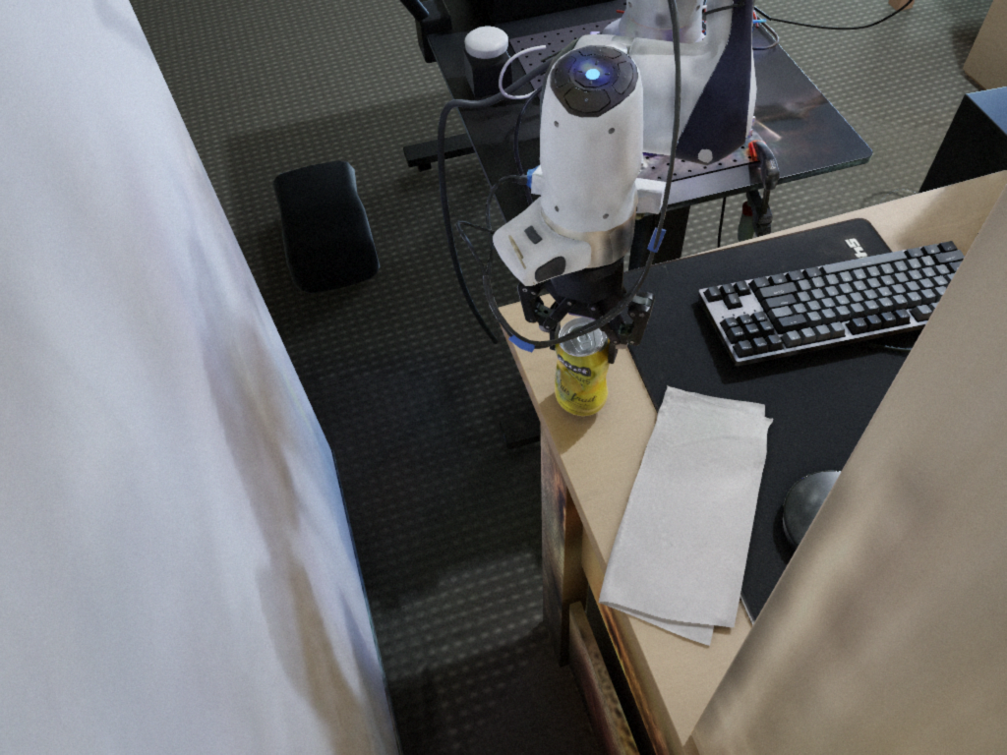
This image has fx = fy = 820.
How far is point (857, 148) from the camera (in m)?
1.31
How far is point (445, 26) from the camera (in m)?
1.55
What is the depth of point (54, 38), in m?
0.67
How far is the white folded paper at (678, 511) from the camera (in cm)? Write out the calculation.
True size ≈ 13.5 cm
Edges: (628, 500), (752, 528)
Apparent size = sqrt((752 - 628)^2 + (528 - 500)^2) = 127 px
Depth = focal length * true size / apparent size = 820 * 13.5 / 127 = 87.2 cm
